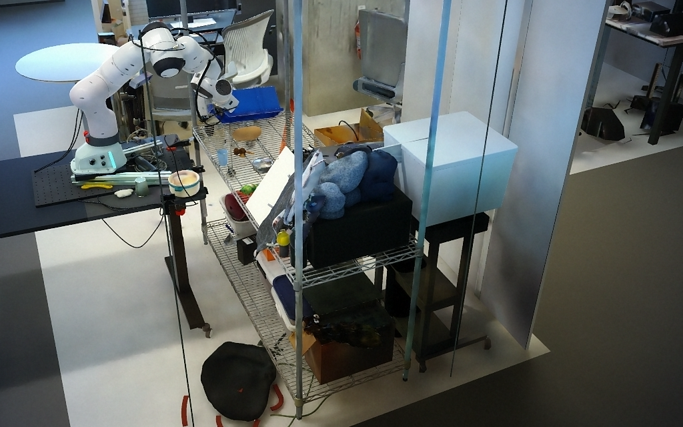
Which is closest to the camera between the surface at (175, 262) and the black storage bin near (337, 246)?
black storage bin near (337, 246)
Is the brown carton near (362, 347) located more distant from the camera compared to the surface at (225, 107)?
No.
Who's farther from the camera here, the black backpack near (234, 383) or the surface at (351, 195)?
black backpack near (234, 383)
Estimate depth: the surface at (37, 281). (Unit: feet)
11.4
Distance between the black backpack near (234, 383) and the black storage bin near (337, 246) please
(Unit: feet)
2.6
